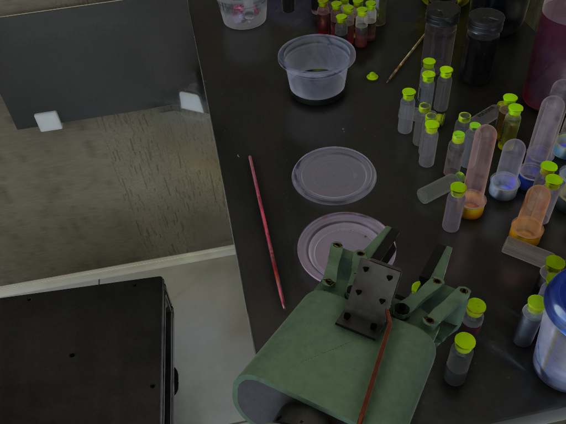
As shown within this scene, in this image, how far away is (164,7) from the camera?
122.2 cm

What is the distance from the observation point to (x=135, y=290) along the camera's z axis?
127.7cm

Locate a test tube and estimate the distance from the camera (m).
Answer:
(544, 139), 0.617 m

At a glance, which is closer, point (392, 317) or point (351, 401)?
point (351, 401)

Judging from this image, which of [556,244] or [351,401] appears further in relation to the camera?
[556,244]

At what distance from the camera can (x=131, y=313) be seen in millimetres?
1236

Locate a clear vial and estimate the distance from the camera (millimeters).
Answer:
(533, 254), 584 millimeters

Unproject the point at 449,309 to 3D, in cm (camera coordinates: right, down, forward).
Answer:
(11.4, 6.6, 40.2)

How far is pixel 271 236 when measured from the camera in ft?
2.11

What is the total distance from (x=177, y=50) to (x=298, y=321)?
3.412ft

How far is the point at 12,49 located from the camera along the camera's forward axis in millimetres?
1224

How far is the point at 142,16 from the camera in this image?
122.6 centimetres

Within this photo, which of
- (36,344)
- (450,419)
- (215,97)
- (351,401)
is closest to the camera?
(351,401)

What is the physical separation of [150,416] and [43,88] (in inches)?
29.11

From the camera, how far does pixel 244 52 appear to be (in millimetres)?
915

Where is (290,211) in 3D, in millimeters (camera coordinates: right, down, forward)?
(8, -1, 669)

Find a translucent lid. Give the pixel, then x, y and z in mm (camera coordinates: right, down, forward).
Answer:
(334, 169), at (62, -52, 713)

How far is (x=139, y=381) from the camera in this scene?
1125mm

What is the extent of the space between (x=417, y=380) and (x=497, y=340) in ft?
0.73

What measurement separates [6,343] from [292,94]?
0.82 m
